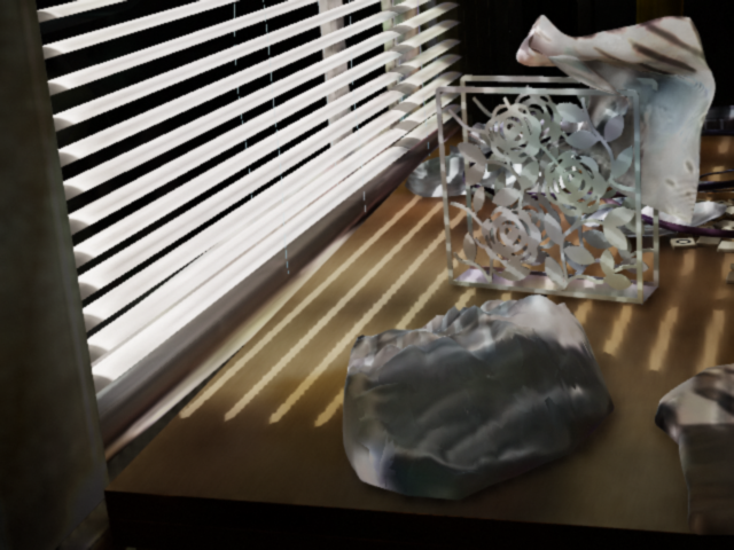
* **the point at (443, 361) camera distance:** 72.0 centimeters
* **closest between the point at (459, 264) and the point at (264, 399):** The point at (264, 399)
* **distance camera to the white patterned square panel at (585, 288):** 97.3 centimeters
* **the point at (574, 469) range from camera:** 70.8 centimeters
